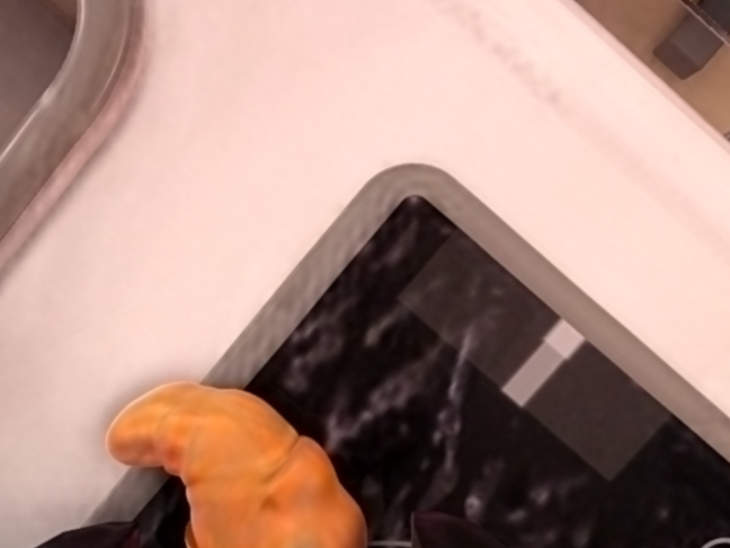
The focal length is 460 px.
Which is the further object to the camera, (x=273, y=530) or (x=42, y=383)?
(x=42, y=383)

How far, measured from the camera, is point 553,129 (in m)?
0.105

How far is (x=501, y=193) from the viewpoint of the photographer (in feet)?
0.342

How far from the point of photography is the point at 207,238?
10.0cm

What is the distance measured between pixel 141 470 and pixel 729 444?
4.95 inches

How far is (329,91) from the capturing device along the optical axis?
0.339 feet

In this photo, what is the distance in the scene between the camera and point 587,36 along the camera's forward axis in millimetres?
107

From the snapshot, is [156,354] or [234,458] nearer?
[234,458]

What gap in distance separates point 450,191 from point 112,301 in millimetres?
77

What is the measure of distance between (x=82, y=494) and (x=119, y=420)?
33 mm

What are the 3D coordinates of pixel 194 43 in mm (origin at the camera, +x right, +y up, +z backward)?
(-37, 48, -102)

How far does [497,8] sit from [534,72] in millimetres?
15

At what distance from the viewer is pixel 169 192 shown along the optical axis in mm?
101

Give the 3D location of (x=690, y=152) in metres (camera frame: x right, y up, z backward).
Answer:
(0.068, 0.025, -0.107)

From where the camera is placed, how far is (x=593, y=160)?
106 millimetres

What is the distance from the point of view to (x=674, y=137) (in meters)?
0.107
